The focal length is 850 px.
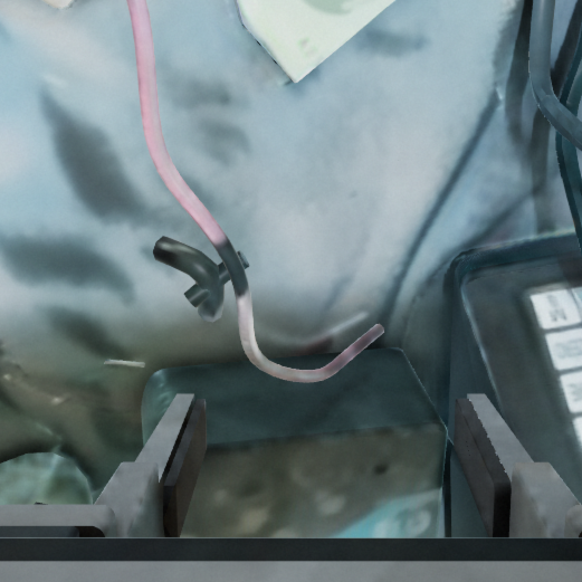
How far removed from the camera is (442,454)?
9.58 inches

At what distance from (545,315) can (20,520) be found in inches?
6.83

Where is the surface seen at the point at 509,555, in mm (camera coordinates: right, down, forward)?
(26, 31, 102)

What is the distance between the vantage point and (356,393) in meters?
0.248

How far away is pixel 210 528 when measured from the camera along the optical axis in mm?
234

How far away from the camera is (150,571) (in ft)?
0.327

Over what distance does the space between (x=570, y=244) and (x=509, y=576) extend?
0.181 m

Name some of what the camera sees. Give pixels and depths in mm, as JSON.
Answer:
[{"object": "dark cord", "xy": [566, 163], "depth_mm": 234}]

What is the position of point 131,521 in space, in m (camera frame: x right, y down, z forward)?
(-0.025, 0.036, 0.134)

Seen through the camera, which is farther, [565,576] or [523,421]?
[523,421]

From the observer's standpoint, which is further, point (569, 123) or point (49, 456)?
point (49, 456)

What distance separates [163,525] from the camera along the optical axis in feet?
0.512

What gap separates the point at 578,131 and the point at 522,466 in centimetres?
9.5

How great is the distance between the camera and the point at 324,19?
0.219m

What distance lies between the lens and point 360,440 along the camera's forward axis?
0.765 ft

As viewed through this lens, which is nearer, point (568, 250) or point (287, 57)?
point (287, 57)

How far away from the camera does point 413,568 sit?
0.099 m
